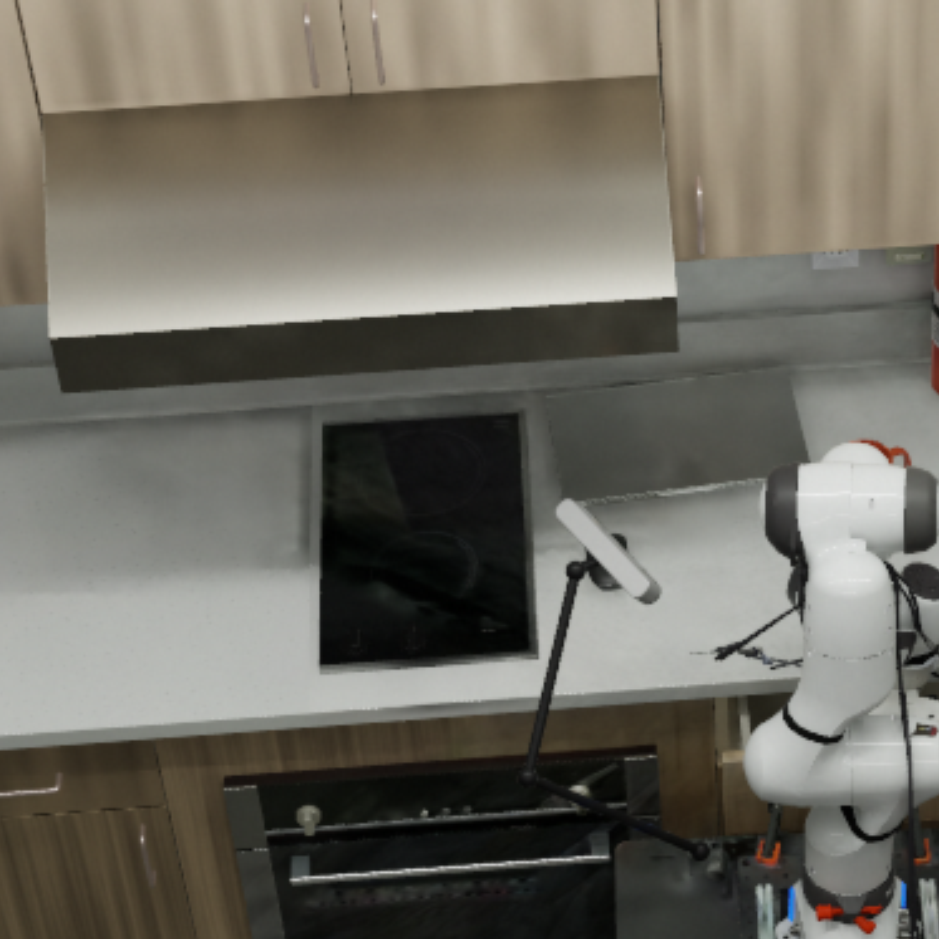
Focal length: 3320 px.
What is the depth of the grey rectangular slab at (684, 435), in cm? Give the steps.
Actual size ≈ 35.8 cm
Edges: (553, 452), (800, 422)
Size in the image = √((800 - 553)² + (452 - 422)²) = 249 px
Distance = focal length × actual size / size in the image = 3320 × 35.8 / 249 = 477.3 cm
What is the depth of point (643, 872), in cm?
442.4
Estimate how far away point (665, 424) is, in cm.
480.8
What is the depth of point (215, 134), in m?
4.07
